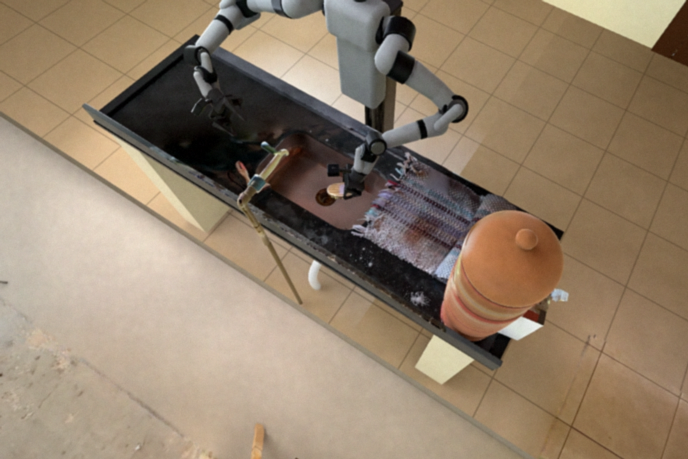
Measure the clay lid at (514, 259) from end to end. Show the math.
Real size ≈ 22.4 cm
Endpoints: (477, 222), (549, 294)
Apparent size = sqrt((549 - 477)^2 + (294 - 222)^2) = 102 px
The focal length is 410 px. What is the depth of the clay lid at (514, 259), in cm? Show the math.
Depth = focal length * real size / apparent size = 410 * 22.4 / 102 = 90.0 cm
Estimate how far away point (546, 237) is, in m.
0.908
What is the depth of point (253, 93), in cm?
175.0
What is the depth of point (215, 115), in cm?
139.8
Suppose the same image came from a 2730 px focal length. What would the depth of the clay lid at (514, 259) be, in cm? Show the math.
Depth = focal length * real size / apparent size = 2730 * 22.4 / 102 = 599.5 cm
